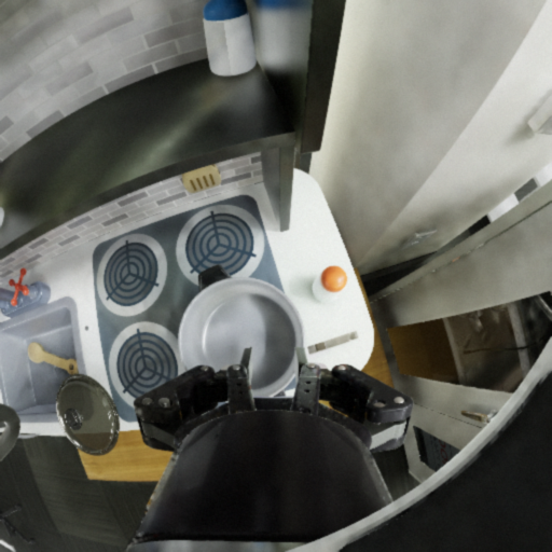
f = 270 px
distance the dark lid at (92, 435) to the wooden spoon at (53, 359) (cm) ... 19.8
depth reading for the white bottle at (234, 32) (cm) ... 11.7
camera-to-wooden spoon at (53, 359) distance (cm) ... 34.9
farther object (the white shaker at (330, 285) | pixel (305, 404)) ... white shaker at (330, 285)
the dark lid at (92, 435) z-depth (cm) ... 24.8
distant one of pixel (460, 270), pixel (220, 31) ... pixel (460, 270)
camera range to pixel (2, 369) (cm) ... 28.9
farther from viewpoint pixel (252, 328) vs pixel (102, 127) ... pixel (252, 328)
